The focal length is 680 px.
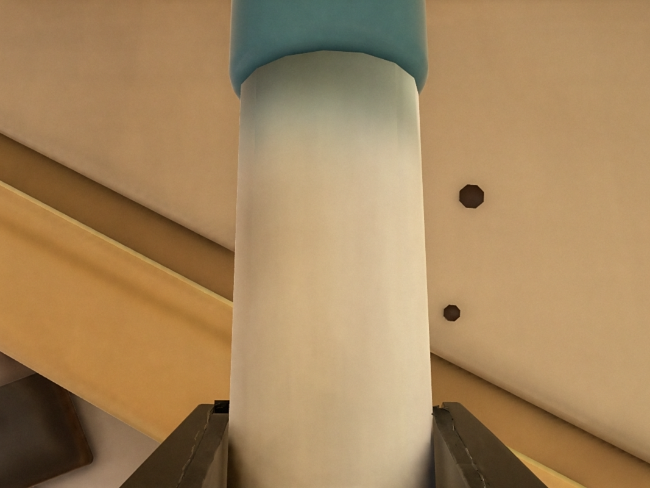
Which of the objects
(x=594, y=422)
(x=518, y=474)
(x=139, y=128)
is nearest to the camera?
(x=518, y=474)

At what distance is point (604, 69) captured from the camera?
19.0 centimetres

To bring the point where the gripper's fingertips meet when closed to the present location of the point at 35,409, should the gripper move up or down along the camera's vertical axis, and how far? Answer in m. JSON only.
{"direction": "down", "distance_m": 0.124}

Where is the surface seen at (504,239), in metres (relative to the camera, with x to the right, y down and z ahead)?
(0.047, -0.001, 0.179)

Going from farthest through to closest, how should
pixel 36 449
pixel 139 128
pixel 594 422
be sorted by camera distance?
1. pixel 36 449
2. pixel 139 128
3. pixel 594 422

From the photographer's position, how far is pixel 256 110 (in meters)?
0.094

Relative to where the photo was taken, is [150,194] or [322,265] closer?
[322,265]

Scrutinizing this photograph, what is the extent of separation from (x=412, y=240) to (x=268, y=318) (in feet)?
0.072

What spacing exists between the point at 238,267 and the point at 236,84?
0.097 ft

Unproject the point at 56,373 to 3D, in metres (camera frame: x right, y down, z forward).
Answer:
(-0.071, 0.034, 0.177)

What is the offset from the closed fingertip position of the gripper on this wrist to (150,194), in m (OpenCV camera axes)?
(-0.049, -0.042, 0.086)

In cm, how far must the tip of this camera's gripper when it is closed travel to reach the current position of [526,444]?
9.1

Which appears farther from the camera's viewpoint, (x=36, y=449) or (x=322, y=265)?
(x=36, y=449)

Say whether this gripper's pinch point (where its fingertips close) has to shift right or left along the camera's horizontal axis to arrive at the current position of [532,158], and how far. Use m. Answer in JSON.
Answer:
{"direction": "right", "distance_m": 0.055}

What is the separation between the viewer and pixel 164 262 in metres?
0.187

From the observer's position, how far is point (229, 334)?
177 millimetres

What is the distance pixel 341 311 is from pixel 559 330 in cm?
10.8

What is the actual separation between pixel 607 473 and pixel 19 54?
0.198 meters

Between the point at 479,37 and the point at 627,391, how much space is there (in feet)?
0.338

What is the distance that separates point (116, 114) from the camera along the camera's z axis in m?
0.192

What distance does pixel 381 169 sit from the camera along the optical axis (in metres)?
0.089

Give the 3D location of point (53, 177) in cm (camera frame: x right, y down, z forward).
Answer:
(-7.9, -1.9, 19.4)

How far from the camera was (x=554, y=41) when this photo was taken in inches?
7.59

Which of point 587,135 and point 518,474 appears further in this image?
point 587,135

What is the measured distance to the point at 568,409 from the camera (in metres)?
0.168

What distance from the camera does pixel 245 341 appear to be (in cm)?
8.6
